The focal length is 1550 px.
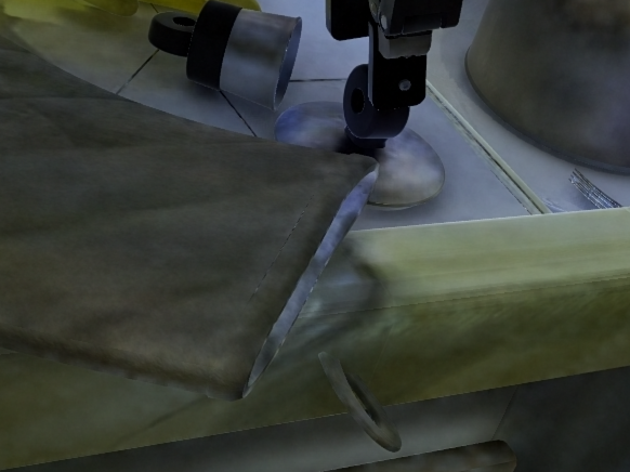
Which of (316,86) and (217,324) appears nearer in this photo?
(217,324)

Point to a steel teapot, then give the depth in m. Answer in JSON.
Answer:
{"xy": [560, 42], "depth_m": 1.067}

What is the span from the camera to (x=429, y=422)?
2.113ft

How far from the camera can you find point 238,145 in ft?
1.90

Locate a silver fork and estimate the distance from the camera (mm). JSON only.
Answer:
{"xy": [606, 204], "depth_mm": 1055}

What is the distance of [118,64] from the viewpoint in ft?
2.19

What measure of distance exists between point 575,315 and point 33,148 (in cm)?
22.6

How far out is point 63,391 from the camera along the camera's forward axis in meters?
0.50

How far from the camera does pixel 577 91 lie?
1.07 meters

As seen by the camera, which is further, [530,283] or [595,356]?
[595,356]

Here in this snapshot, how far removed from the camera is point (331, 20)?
64.5 cm

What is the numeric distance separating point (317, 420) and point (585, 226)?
14.7cm

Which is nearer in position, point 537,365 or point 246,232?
point 246,232

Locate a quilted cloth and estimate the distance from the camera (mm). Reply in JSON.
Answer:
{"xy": [57, 204], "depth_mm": 512}

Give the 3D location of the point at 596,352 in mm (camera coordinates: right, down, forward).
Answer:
(118, 49, 646)

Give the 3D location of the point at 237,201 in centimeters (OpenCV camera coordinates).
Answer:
(-2.7, -1.2, 53.2)

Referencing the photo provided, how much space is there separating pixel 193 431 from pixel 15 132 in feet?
0.41

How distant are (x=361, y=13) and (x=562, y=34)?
1.468 feet

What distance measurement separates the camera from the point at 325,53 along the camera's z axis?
729 millimetres

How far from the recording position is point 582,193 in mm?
1047
